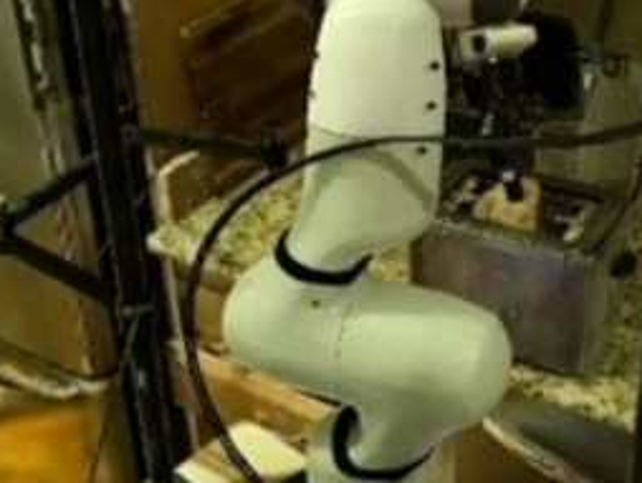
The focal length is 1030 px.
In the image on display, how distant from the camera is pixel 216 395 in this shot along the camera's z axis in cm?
176.8

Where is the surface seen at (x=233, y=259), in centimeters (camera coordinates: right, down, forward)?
(-13.7, 2.7, 162.7)

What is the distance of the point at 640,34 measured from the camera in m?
1.730

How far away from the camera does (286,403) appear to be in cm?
166.2

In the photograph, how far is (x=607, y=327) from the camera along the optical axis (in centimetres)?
136.4

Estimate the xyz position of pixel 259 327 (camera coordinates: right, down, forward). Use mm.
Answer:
(-52, 72, 882)

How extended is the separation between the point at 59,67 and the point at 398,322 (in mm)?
825

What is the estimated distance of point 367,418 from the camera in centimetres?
87.8

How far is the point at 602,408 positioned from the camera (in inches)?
51.55

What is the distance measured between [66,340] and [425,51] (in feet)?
3.666

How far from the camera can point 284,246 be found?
86.9cm

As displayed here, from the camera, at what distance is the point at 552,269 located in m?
1.260

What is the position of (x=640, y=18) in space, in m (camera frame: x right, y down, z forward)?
(0.535, -0.372, 1.717)

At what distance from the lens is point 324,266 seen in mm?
835

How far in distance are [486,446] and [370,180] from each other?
808mm

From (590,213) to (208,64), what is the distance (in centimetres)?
67.4
